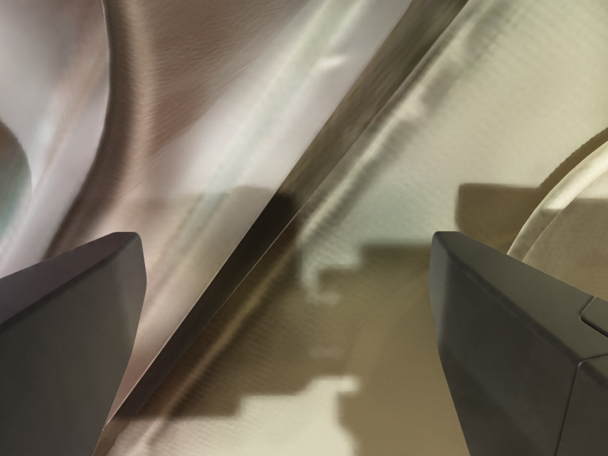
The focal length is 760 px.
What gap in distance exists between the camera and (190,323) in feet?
0.654

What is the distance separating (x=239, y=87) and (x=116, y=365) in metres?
0.075

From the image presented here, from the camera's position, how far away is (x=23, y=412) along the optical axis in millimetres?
81

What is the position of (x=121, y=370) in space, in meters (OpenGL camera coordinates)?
(-0.026, -0.020, -0.109)

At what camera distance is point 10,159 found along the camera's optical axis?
0.308 meters

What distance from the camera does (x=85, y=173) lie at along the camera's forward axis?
18.7 cm

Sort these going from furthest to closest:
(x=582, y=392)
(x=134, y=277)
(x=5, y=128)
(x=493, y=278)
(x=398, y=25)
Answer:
(x=5, y=128)
(x=398, y=25)
(x=134, y=277)
(x=493, y=278)
(x=582, y=392)

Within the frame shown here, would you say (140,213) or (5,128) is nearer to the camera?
(140,213)

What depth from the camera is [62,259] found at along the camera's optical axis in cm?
10.1

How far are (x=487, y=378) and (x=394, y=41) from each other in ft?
0.274

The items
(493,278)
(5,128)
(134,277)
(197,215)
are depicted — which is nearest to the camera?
(493,278)

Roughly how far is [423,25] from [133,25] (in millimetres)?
58

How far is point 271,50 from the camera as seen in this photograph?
158 mm

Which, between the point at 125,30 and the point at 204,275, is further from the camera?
the point at 204,275

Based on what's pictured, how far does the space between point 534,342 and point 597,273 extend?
11.4 cm

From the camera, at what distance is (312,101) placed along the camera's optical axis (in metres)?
0.160

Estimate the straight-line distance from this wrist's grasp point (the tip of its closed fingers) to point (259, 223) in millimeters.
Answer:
60

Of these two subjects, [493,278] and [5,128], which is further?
[5,128]

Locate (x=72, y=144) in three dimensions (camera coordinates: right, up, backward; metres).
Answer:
(-0.073, 0.026, -0.242)

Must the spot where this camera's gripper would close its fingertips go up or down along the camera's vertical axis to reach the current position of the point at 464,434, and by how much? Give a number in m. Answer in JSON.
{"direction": "down", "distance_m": 0.024}

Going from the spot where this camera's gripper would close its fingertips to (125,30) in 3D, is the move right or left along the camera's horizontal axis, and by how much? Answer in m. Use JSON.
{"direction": "left", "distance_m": 0.034}

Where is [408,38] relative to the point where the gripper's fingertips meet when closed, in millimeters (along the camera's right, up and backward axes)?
(24, 42, -32)

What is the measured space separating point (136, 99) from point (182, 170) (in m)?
0.019

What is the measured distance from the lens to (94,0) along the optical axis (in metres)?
0.268

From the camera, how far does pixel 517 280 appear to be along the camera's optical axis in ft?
0.297

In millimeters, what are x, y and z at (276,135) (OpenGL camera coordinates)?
(-6, 20, -165)
